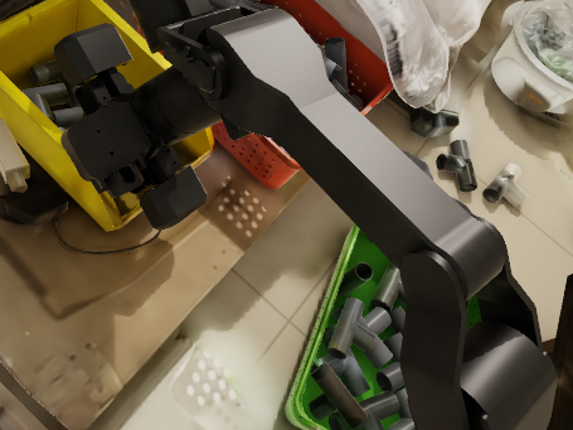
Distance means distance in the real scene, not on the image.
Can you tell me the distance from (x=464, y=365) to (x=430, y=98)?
0.399 meters

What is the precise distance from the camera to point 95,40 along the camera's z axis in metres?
0.466

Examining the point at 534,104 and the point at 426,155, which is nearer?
the point at 426,155

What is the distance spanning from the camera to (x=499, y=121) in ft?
3.089

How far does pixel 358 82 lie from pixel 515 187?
30.4 centimetres

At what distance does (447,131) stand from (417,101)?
0.239 metres

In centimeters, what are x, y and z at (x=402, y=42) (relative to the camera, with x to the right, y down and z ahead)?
(12.4, -18.6, 61.0)

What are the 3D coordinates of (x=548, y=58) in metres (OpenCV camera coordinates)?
(0.414, -0.250, 0.923)

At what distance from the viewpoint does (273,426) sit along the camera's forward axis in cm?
59.0

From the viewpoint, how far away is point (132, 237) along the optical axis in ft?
1.810

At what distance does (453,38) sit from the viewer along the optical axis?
0.658m

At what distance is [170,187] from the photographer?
0.498 metres

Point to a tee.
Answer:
(353,411)

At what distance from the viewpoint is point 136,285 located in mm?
533

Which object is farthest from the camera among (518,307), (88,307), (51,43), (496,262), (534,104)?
(534,104)

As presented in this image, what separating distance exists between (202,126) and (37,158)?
207mm

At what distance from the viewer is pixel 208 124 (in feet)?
1.433

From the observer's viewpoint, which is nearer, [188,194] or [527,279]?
[188,194]
